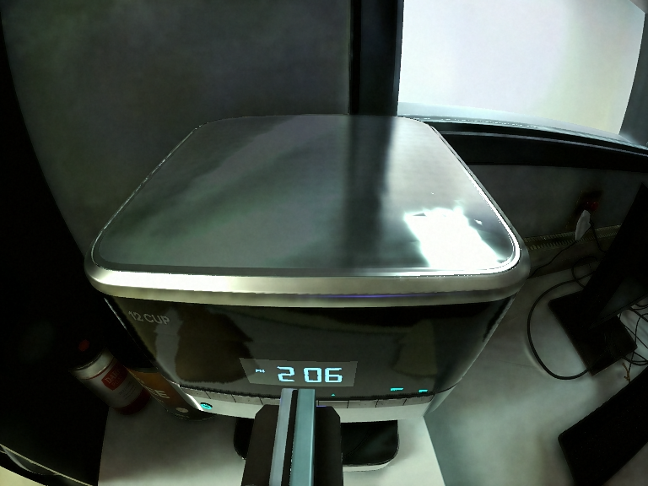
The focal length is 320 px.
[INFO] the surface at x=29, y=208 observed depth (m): 0.280
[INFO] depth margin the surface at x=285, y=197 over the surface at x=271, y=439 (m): 0.072
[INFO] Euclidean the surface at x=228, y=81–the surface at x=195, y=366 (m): 0.292
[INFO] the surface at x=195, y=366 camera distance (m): 0.138
